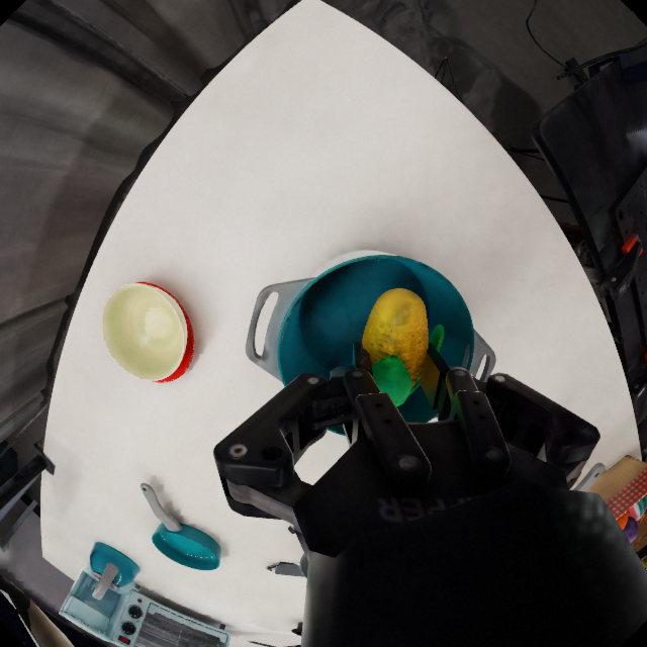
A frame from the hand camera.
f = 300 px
The small teal frying pan near 194,555 is at a depth of 37.2cm.
The small pale green bowl near 142,318 appears at a camera distance of 23.6cm.
Of the yellow toy food near 391,363 and point 270,549, the more remote from the camera is point 270,549.
Straight-line distance, the yellow toy food near 391,363 to point 57,112: 84.1cm.
The estimated depth of point 452,34 from the camera is 68.7cm.
The depth at point 160,148 is 19.7cm.
